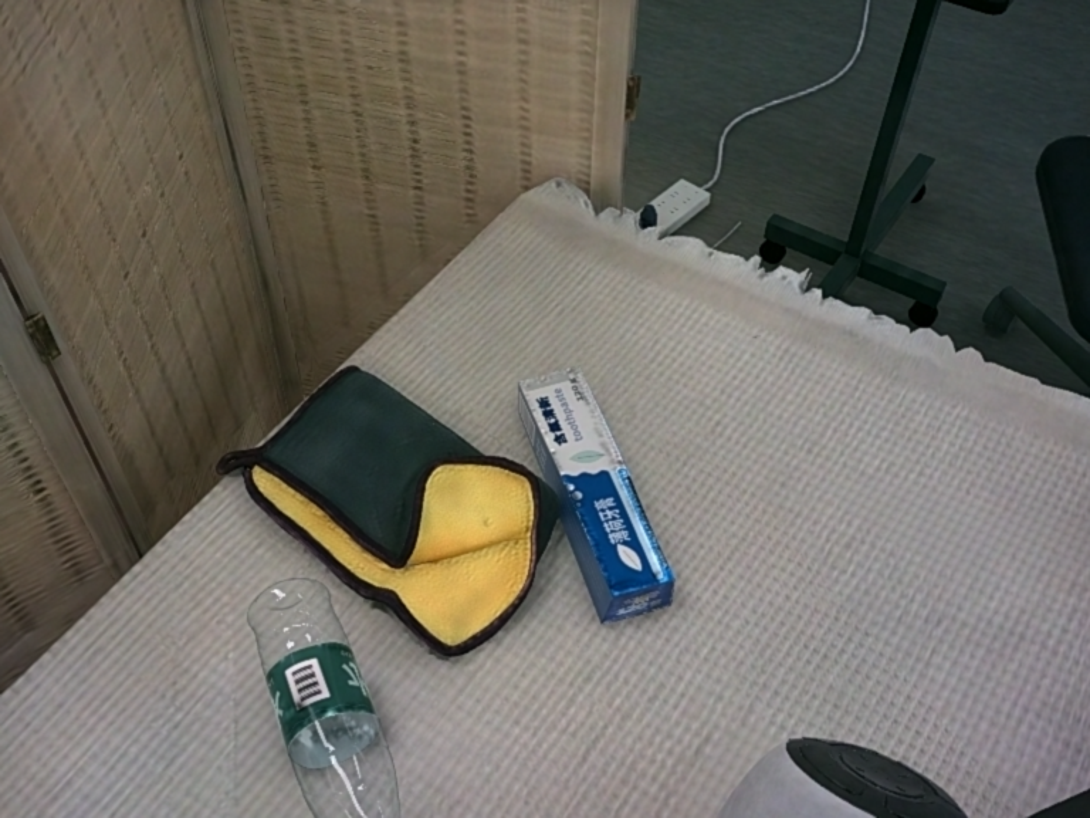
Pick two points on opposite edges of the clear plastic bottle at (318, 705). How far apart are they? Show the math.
True span ≈ 6.1 cm
Edge pixels: (278, 719), (367, 690)
Span in pixels = √((367 - 278)² + (719 - 690)²) = 94 px
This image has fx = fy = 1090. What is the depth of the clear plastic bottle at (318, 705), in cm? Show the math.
Depth = focal length × true span / span in pixels = 1090 × 6.1 / 94 = 70.7 cm
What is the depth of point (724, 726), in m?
0.783
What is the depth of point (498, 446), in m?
0.952
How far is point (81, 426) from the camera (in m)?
0.945
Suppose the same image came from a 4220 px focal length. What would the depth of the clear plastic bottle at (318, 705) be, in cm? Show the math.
Depth = focal length × true span / span in pixels = 4220 × 6.1 / 94 = 273.9 cm
